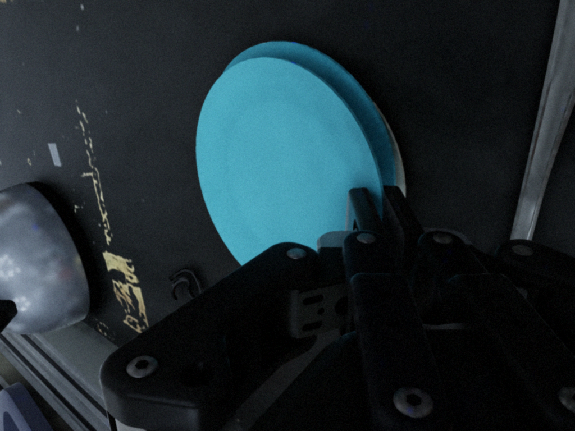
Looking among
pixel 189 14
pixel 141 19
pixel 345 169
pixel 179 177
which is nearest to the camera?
pixel 345 169

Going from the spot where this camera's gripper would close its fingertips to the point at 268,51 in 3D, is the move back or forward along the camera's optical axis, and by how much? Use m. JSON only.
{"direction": "forward", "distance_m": 0.024}

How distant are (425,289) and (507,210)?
0.06 meters

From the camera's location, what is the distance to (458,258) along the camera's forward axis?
0.384ft

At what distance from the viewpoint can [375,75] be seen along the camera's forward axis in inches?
7.33

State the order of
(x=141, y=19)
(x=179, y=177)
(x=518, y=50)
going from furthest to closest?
(x=179, y=177), (x=141, y=19), (x=518, y=50)

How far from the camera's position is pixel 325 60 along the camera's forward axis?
180 mm

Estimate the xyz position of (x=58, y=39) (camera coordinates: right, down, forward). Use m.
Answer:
(-0.157, -0.121, 0.335)

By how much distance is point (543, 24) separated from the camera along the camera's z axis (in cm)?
14.4

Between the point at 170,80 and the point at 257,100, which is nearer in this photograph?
the point at 257,100

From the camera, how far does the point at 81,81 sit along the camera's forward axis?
0.33 meters

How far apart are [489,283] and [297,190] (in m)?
0.10

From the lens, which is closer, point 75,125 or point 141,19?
point 141,19

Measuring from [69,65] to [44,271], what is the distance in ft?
0.55

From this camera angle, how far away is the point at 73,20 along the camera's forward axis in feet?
1.03

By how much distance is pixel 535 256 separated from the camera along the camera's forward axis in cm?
11.8

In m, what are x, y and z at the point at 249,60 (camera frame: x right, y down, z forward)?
(-0.014, -0.058, 0.182)

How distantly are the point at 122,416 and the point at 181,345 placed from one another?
15 millimetres

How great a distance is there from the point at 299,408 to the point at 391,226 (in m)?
0.08

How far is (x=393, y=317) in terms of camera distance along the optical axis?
90 millimetres

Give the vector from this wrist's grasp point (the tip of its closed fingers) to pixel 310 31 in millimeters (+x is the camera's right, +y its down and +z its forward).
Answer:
(-20, -73, 27)

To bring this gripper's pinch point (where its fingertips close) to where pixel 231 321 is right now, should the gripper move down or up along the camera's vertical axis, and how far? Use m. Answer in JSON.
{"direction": "down", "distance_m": 0.023}

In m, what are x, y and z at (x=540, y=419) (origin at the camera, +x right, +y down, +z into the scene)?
(0.038, 0.030, 0.073)

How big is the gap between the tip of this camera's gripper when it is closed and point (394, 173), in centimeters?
2.0

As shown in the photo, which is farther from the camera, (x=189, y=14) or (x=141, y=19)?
(x=141, y=19)

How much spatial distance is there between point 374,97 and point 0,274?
33.8cm

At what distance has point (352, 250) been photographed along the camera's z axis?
120mm
